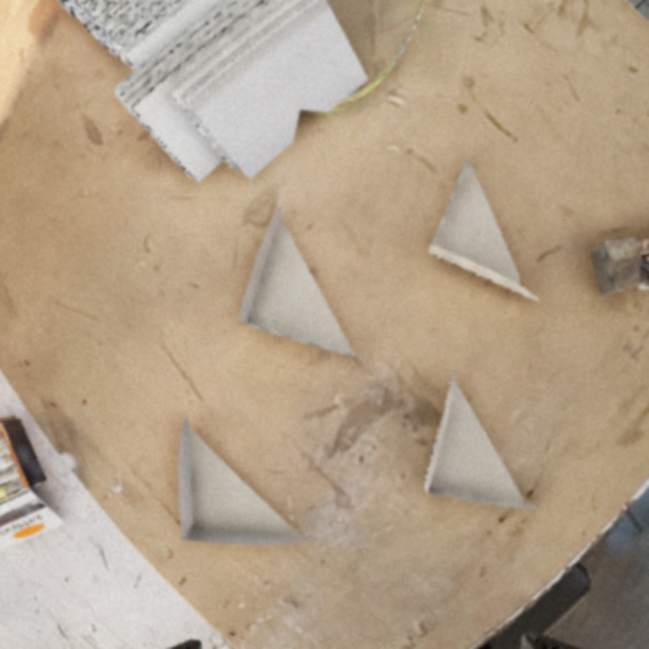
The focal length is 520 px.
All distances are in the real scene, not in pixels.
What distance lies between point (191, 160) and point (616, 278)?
248 mm

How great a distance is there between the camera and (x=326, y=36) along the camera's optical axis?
0.258 metres

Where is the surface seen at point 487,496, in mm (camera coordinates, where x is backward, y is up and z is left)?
(-272, -97, -90)

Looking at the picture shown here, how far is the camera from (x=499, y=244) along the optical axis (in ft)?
0.914

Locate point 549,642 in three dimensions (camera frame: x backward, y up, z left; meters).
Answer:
(-0.115, -0.088, -0.060)

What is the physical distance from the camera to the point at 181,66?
24.4 cm

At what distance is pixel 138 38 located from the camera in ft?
0.791

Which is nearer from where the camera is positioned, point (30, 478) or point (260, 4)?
point (260, 4)

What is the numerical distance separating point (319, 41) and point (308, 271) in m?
0.130

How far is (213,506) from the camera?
279mm

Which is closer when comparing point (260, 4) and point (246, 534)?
point (260, 4)

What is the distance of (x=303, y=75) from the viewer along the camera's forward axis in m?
0.266

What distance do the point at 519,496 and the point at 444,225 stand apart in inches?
6.29

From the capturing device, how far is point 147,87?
246mm

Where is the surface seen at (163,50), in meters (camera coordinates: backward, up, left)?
(-0.248, 0.149, 0.090)

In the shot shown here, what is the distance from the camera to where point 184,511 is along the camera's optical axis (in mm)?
267

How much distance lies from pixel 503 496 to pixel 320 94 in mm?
252

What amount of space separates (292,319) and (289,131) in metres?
0.107

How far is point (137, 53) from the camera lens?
9.63 inches

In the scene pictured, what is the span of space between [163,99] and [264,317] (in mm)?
131
